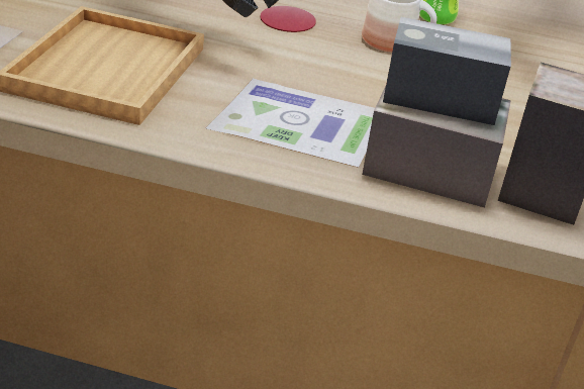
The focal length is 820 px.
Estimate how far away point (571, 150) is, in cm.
91.5
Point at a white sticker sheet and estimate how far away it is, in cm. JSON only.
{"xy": [313, 131], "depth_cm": 104.9}
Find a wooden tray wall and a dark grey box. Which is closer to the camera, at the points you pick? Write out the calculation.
Wooden tray wall: pixel (179, 32), depth: about 118.4 cm
Dark grey box: pixel (416, 81), depth: about 93.7 cm
Depths: 93.7 < 118.4
Closer: dark grey box
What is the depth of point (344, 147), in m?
1.029
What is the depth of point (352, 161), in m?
1.005
